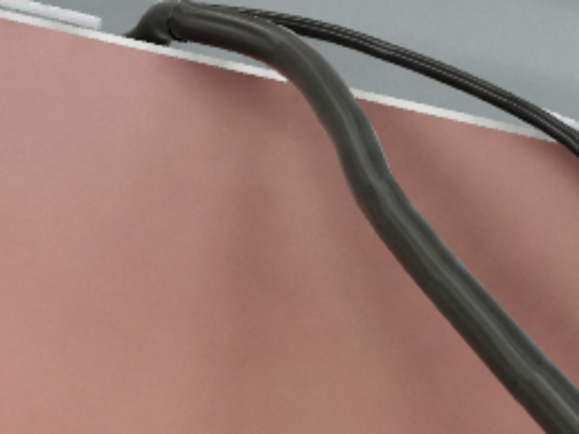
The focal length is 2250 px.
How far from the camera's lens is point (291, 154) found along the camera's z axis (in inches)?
21.48

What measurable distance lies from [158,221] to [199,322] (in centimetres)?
3.2

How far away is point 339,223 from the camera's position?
0.531 m

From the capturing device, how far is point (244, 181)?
540 mm

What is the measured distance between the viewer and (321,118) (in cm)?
51.5

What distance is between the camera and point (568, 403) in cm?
41.2

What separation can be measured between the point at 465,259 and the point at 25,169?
10.9 cm

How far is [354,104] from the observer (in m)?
0.512

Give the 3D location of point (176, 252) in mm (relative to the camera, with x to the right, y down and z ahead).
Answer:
(-26, 8, 527)

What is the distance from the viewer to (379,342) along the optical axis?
0.508 m

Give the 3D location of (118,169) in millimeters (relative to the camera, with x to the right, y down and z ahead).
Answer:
(-41, -11, 544)

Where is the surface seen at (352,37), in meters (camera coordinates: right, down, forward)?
(0.016, -0.045, 0.565)

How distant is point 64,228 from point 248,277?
4.7 centimetres

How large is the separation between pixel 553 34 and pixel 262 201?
1061 millimetres

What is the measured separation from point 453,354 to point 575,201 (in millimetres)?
54

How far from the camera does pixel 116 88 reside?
0.561 metres

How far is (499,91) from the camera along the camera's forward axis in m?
0.551
